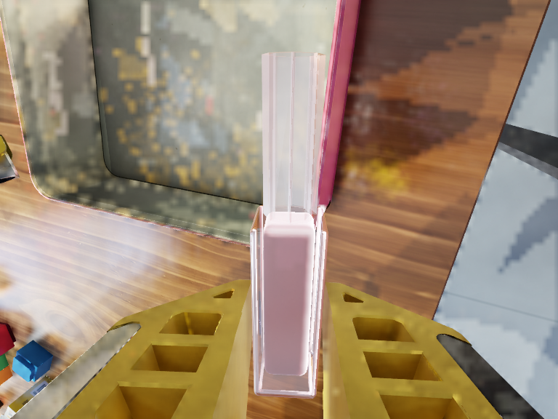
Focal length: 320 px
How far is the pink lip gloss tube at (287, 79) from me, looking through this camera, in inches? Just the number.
2.4
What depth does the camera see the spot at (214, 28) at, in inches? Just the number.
7.6
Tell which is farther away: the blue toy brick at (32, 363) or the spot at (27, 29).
blue toy brick at (32, 363)
